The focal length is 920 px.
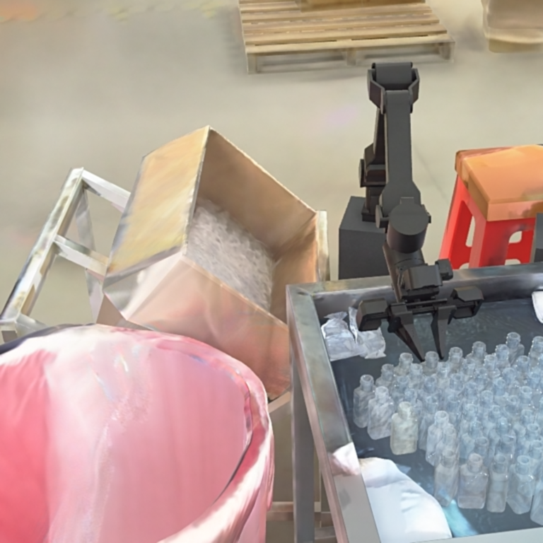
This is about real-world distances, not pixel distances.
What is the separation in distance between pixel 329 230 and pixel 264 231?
1089 millimetres

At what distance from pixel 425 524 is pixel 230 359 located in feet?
1.654

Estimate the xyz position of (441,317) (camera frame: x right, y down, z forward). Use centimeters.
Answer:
(25.2, 6.9, 136.6)

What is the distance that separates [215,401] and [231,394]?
0.063 meters

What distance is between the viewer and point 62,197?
204.8 cm

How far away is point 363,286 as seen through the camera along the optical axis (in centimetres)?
156.4

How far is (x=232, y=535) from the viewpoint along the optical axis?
4.220ft

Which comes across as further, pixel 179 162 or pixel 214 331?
pixel 179 162

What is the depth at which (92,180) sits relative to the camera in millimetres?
2154

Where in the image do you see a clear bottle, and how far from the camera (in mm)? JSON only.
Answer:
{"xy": [496, 478], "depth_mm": 1174}

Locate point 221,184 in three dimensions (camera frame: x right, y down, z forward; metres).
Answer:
(-0.114, -0.197, 2.102)

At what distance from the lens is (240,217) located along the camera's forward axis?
2150 mm

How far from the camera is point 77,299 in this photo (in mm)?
2922

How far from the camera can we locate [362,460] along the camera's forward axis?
4.129ft

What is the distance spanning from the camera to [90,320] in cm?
282.3

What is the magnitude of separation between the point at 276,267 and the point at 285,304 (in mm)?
182

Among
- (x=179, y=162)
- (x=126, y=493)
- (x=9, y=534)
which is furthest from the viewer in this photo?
(x=179, y=162)

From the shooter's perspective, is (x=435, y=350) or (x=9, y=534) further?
(x=9, y=534)
